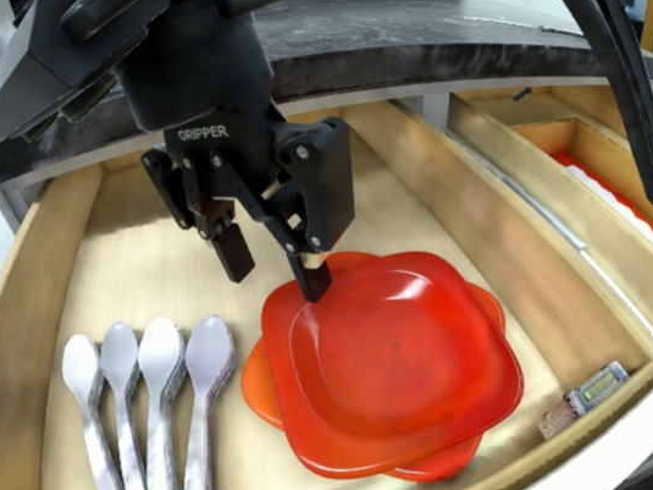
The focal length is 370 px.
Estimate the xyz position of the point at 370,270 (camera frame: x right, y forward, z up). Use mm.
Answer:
(32, 272, -19)

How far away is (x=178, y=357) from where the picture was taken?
0.22 m

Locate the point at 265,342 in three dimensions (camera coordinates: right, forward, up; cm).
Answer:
(-3.9, 23.2, -6.3)

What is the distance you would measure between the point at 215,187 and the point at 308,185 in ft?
0.22

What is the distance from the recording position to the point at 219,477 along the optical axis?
182 millimetres

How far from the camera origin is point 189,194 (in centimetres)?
20.2

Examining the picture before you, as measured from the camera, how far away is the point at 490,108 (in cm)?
54.6

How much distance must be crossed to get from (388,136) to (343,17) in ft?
0.56

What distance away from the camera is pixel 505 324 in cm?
25.1

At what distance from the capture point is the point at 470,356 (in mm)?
223

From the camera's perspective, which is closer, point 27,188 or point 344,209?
point 344,209

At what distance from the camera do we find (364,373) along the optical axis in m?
0.23

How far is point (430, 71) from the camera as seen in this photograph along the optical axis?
29.8 cm

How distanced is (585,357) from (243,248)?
23.6 cm

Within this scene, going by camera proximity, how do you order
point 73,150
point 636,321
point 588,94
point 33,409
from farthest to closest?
point 588,94, point 73,150, point 33,409, point 636,321

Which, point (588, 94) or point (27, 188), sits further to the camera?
point (588, 94)

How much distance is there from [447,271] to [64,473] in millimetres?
306
